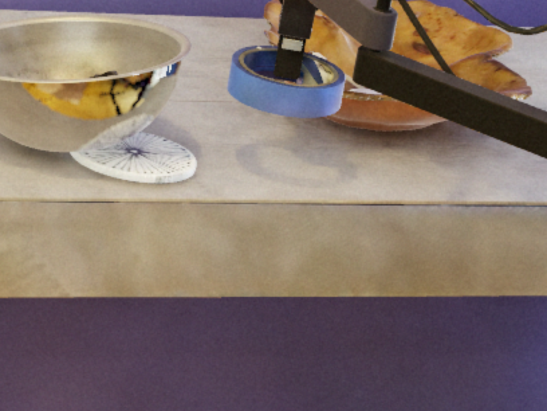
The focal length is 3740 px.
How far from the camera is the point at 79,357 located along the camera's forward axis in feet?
11.634

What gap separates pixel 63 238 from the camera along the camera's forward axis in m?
2.941

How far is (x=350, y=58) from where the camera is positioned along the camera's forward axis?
131.35 inches

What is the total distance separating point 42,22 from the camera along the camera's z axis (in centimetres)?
309.8

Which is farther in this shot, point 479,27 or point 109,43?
point 479,27

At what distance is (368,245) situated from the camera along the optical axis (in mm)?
3064

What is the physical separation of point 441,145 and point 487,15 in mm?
359

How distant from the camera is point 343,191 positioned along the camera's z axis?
10.029 feet

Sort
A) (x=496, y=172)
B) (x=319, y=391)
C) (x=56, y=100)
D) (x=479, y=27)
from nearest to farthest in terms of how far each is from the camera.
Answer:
1. (x=56, y=100)
2. (x=496, y=172)
3. (x=479, y=27)
4. (x=319, y=391)

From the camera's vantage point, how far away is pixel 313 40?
3324 mm

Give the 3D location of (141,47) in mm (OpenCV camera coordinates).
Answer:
(-109, -130, 3085)

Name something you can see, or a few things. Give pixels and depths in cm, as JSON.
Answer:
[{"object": "silver bowl", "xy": [59, 98], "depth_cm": 293.3}, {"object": "blue tape roll", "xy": [246, 73], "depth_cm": 301.0}]

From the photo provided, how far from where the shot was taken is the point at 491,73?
10.762ft

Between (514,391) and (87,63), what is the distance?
2.807ft

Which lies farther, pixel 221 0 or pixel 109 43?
pixel 221 0

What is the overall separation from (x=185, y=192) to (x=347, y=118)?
25.2cm

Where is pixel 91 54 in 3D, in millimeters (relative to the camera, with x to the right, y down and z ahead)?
(-151, -125, 3103)

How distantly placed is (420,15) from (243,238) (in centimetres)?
46.7
